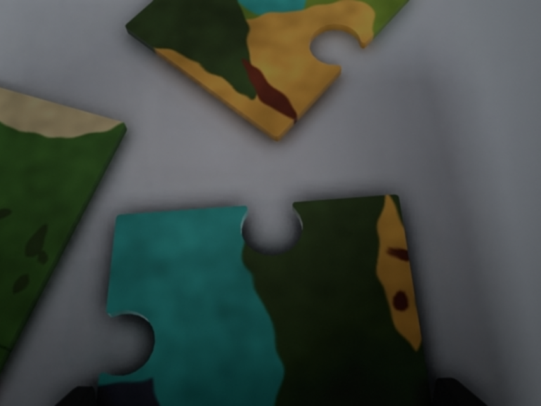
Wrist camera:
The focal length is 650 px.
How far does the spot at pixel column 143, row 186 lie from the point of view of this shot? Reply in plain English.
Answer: The camera sees the spot at pixel column 143, row 186 at a depth of 14.6 cm.
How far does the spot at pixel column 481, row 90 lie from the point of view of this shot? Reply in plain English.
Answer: The camera sees the spot at pixel column 481, row 90 at a depth of 15.2 cm.
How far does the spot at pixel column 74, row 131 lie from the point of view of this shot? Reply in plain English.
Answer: The camera sees the spot at pixel column 74, row 131 at a depth of 14.9 cm.
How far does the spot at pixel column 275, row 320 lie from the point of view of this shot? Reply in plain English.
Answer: The camera sees the spot at pixel column 275, row 320 at a depth of 12.2 cm.
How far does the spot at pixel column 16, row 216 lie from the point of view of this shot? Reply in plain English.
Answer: The camera sees the spot at pixel column 16, row 216 at a depth of 14.1 cm.
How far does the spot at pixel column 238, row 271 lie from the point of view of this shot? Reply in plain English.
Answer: The camera sees the spot at pixel column 238, row 271 at a depth of 12.6 cm.
